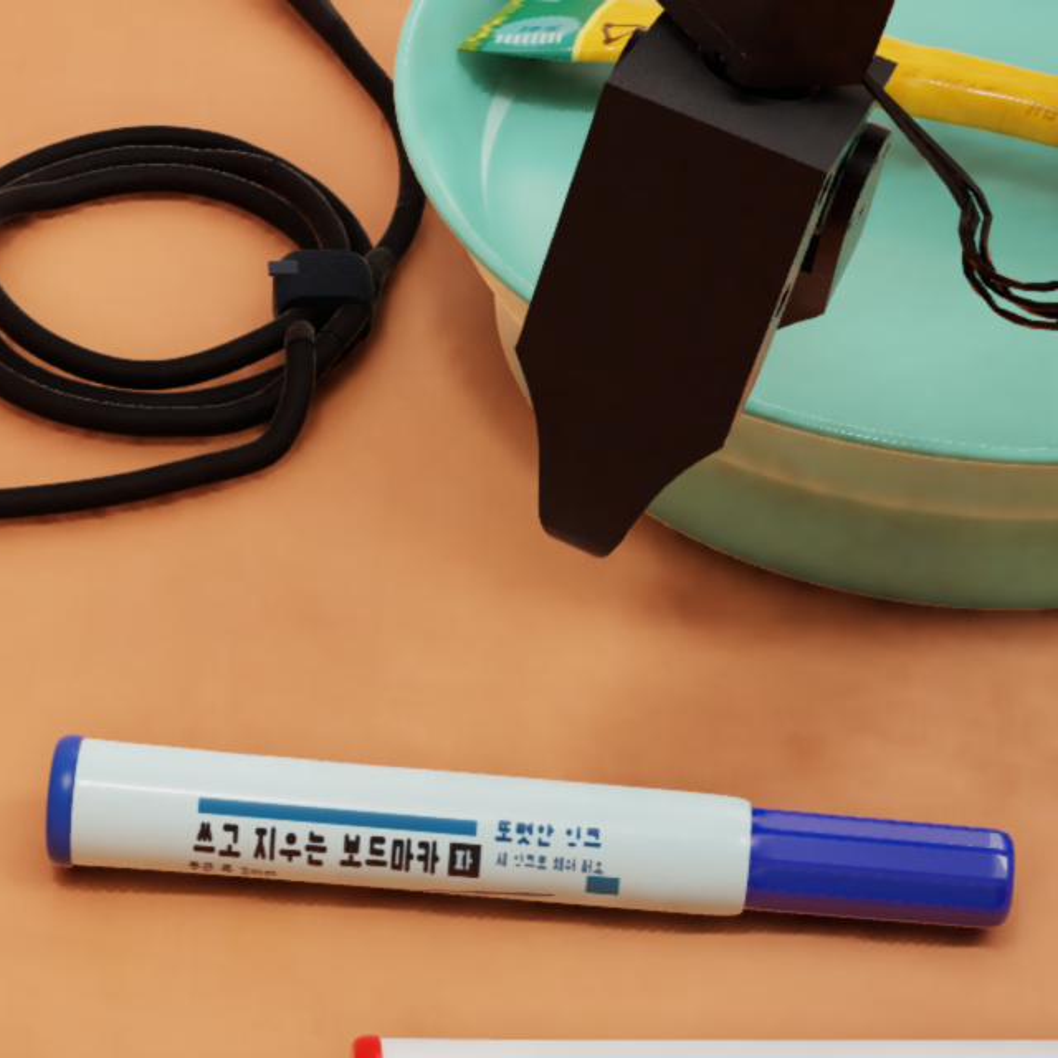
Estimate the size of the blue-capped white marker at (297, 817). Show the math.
Actual size: about 9.7 cm
Endpoints: (46, 799), (750, 851)
Size in the image = sqrt((750 - 46)^2 + (851 - 799)^2) = 706 px
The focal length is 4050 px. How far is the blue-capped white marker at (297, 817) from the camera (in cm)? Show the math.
Depth = focal length * actual size / size in the image = 4050 * 9.7 / 706 = 55.6 cm
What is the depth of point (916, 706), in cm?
60.3
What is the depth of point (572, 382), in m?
0.521
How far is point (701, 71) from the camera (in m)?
0.509
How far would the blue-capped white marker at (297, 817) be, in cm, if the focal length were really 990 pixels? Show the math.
Depth = focal length * actual size / size in the image = 990 * 9.7 / 706 = 13.6 cm
